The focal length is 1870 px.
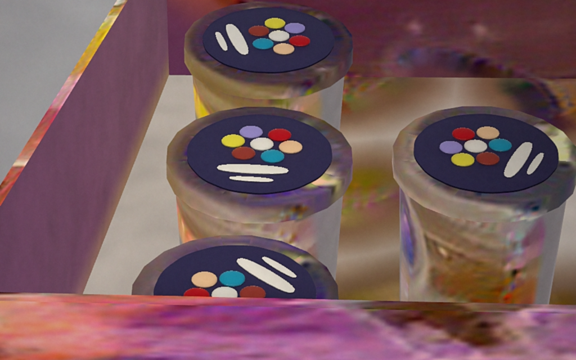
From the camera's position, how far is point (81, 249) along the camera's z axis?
503mm

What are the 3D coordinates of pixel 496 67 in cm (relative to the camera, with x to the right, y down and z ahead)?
(6.8, -3.6, 60.6)

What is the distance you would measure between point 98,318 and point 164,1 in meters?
0.215

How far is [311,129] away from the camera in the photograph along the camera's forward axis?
1.596 feet

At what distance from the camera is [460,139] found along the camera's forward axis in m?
0.482

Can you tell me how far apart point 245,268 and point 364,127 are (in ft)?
0.513

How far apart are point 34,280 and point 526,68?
0.699 ft

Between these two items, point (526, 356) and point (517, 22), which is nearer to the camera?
point (526, 356)

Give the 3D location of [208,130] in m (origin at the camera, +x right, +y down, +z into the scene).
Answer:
(-0.021, -0.013, 0.485)

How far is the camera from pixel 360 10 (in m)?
0.595

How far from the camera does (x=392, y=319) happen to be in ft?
1.280

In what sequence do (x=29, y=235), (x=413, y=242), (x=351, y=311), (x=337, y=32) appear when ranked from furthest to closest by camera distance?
(x=337, y=32) > (x=413, y=242) > (x=29, y=235) > (x=351, y=311)

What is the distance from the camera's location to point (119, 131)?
538 millimetres

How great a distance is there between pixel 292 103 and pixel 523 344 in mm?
142

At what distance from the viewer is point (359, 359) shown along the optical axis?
1.300ft

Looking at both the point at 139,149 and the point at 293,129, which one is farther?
the point at 139,149

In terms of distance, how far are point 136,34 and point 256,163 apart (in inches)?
3.74

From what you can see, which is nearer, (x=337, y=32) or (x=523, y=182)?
(x=523, y=182)

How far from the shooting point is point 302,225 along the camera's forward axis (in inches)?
18.39

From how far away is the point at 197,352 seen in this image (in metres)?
0.396

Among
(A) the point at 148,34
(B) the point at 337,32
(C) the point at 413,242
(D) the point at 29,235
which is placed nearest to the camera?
(D) the point at 29,235

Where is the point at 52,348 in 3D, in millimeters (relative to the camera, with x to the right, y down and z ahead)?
(-50, 36, 397)

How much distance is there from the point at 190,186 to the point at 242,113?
0.121 ft
